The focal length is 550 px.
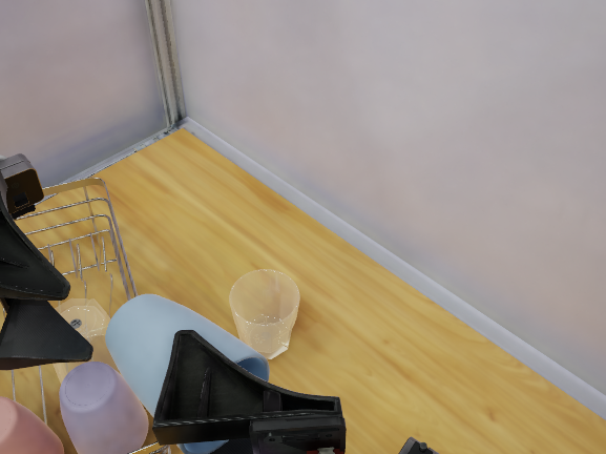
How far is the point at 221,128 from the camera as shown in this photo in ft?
3.296

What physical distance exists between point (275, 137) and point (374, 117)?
0.225 m

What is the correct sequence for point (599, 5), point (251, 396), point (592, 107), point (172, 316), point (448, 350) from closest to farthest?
point (251, 396) < point (172, 316) < point (599, 5) < point (592, 107) < point (448, 350)

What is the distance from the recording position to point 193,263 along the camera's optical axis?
0.798 meters

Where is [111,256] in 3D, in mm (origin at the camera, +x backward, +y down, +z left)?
(-801, 44, 282)

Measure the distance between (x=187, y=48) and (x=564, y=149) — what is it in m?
0.650

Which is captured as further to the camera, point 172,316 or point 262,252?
point 262,252

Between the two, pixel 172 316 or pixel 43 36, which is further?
pixel 43 36

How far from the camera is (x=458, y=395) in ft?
2.193

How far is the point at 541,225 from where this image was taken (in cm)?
62.6

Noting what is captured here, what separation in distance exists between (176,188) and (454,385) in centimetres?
52.5

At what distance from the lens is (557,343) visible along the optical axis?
69.9 cm

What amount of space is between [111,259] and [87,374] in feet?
0.984

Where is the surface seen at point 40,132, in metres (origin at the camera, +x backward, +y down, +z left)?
(-0.891, -0.154, 0.431)

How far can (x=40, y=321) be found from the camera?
456mm

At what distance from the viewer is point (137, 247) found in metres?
0.816

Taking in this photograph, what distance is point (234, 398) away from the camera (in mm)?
315
